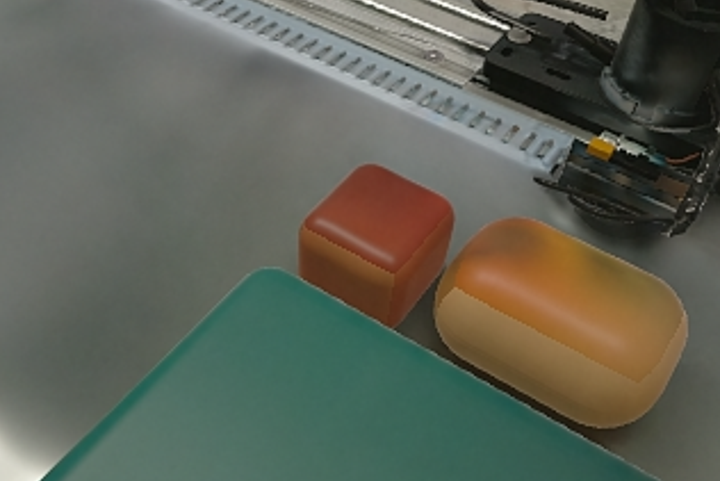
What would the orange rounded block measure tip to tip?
It's about 0.095 metres long.
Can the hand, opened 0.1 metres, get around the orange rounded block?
Yes
